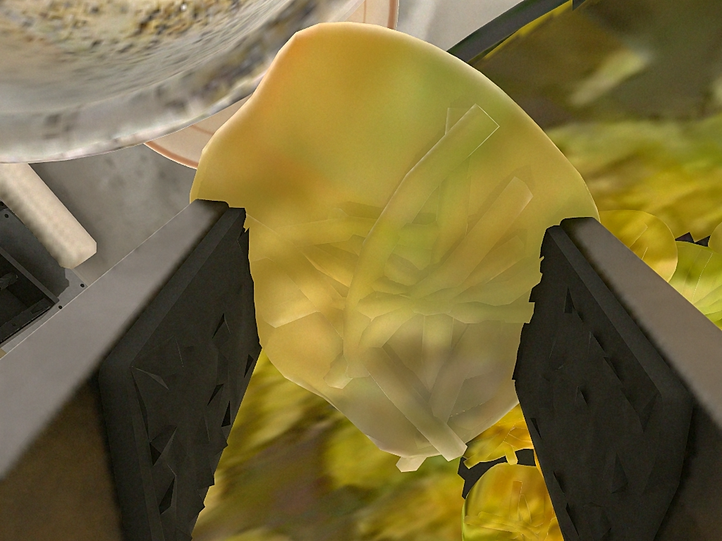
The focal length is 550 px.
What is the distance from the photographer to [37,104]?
11.8cm

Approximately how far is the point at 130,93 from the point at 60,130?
0.62 inches

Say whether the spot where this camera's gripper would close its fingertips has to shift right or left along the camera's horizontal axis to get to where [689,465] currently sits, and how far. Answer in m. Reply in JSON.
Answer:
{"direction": "right", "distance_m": 0.018}

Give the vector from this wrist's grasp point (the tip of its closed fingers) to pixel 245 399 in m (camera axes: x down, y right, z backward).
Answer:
(0.037, -0.037, -0.075)

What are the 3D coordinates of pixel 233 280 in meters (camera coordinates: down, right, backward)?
(0.001, -0.015, -0.064)

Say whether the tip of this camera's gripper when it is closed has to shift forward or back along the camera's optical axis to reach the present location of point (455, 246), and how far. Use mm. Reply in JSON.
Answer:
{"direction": "back", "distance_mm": 21}

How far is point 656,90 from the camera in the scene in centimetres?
12.9

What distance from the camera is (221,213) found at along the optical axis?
6.6cm

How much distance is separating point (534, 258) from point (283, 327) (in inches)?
1.35

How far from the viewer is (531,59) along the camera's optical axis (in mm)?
108

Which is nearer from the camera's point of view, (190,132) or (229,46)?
(229,46)

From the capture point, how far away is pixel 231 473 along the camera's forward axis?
0.553ft

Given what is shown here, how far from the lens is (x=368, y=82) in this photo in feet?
0.20

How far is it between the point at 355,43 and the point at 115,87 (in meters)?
0.08

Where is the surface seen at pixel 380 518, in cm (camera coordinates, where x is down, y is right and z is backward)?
(9.8, 0.8, -21.6)

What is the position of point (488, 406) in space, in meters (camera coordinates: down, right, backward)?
(0.018, 0.017, -0.073)

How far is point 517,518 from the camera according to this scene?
215 millimetres

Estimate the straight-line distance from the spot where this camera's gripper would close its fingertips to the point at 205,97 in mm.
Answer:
53

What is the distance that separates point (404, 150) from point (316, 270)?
0.061 feet

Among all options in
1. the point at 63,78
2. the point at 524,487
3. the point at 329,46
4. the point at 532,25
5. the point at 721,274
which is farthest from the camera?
the point at 524,487

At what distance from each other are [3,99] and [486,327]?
0.389ft

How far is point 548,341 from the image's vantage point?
0.201 ft

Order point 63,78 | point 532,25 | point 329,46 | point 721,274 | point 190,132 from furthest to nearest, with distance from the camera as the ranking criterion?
point 190,132 > point 721,274 > point 63,78 > point 532,25 > point 329,46

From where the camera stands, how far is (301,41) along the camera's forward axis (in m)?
0.06

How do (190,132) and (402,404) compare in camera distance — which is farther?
(190,132)

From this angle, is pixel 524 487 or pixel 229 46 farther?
pixel 524 487

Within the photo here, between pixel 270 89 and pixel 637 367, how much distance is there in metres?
0.05
